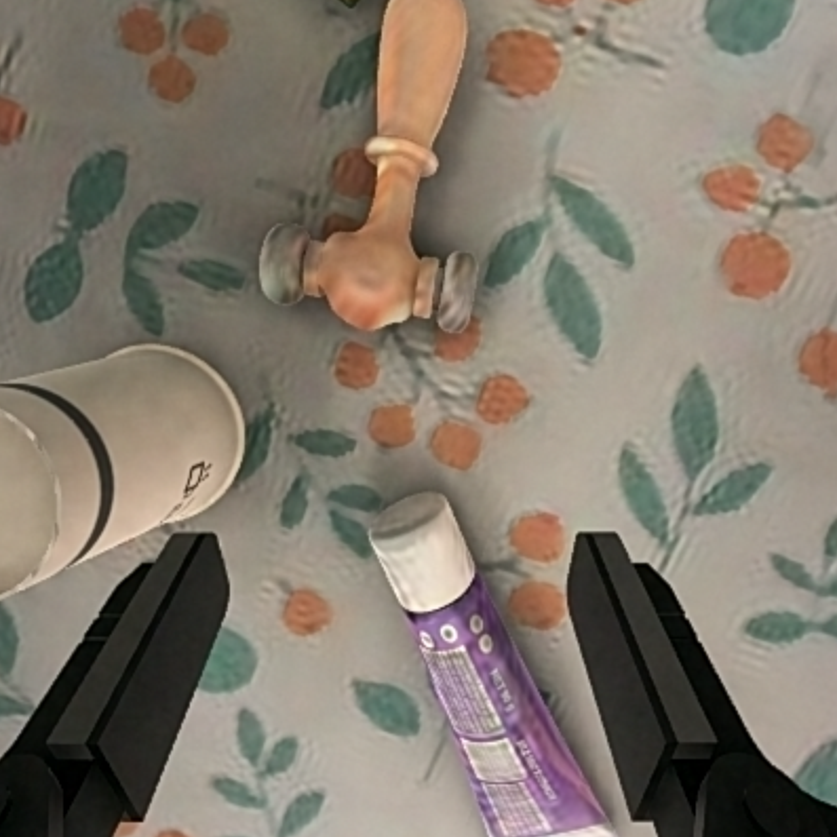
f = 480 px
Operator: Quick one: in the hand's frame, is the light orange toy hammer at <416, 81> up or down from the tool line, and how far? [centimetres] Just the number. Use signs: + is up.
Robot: +9.2
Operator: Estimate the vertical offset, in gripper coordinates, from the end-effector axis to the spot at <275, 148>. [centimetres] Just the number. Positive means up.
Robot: +6.9
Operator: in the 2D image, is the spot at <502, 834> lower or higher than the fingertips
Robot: lower
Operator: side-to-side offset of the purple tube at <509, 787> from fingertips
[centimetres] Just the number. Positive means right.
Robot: +3.9
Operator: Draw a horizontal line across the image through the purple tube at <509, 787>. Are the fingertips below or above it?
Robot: above
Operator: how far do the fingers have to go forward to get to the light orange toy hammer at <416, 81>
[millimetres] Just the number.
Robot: 121
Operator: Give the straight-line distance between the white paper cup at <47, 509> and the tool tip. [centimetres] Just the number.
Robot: 9.3
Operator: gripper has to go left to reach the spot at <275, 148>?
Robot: yes
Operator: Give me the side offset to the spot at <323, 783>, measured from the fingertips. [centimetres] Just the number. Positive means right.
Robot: -3.8
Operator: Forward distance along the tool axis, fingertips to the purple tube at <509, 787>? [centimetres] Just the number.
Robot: 2.0
